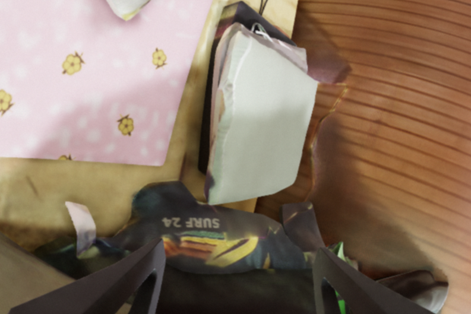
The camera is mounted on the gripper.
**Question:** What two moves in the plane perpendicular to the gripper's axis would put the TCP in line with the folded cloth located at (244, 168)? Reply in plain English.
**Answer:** In the end effector's frame, pointing the fingers straight at the folded cloth located at (244, 168) calls for a shift of 5 mm to the right and 47 mm down.

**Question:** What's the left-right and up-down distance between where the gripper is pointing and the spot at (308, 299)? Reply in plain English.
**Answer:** I'd say 82 mm to the right and 161 mm down.

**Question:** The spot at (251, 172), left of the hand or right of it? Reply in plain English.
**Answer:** Easy: right.

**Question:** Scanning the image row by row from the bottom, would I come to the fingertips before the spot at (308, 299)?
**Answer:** No.

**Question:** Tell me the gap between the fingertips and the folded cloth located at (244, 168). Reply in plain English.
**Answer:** Distance is 212 mm.

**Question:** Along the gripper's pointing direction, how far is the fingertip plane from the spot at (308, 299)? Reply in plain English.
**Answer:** 98 mm from the fingertips.

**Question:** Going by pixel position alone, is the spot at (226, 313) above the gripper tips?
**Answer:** No.

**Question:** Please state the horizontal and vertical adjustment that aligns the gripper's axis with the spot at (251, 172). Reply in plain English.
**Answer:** To line the gripper up with the spot at (251, 172) in its own frame, it should move 14 mm to the right and 57 mm down.

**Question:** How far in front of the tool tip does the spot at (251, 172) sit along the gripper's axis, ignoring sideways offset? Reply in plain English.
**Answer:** Around 218 mm to go.

